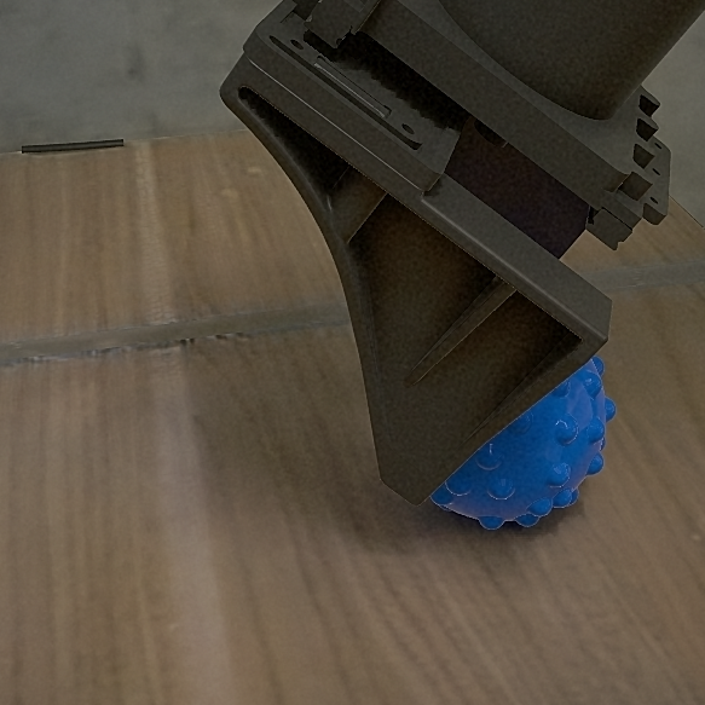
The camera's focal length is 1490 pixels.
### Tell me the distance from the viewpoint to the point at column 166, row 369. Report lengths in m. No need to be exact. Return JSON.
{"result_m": 0.50}

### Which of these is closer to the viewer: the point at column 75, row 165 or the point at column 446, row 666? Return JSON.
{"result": "point at column 446, row 666"}

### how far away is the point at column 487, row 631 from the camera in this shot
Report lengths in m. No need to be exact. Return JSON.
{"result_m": 0.37}

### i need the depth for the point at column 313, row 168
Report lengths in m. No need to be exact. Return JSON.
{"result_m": 0.33}

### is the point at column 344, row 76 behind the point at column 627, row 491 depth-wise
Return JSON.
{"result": false}

